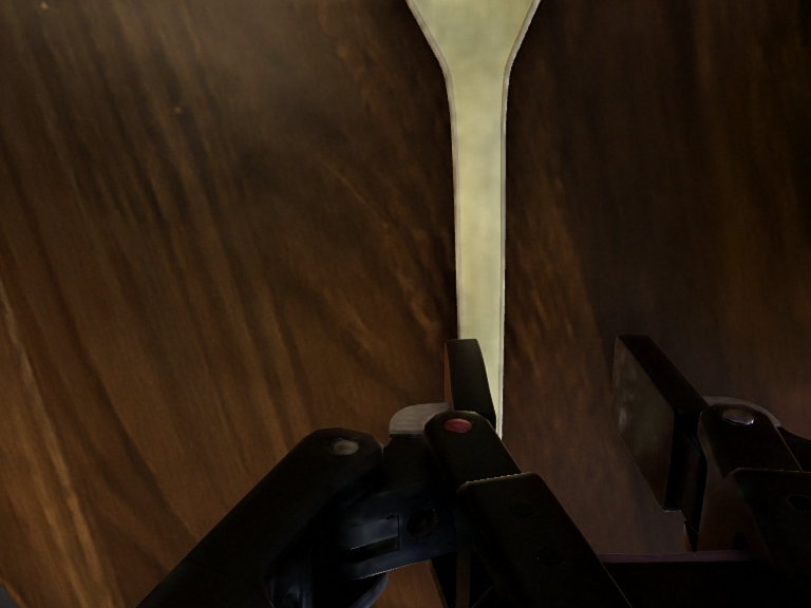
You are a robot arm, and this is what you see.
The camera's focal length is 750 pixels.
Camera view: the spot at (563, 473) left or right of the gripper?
Right, as far as I can tell.

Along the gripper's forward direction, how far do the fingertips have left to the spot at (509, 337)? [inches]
0.9 inches forward.

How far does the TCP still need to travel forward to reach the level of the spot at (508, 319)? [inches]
0.9 inches ahead.

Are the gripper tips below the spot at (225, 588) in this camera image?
No.

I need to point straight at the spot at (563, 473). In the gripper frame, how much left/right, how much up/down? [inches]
Go 0.4 inches right and 1.4 inches down.

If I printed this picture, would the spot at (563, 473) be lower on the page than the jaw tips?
Yes.

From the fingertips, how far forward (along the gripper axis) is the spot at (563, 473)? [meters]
0.016 meters from the fingertips.

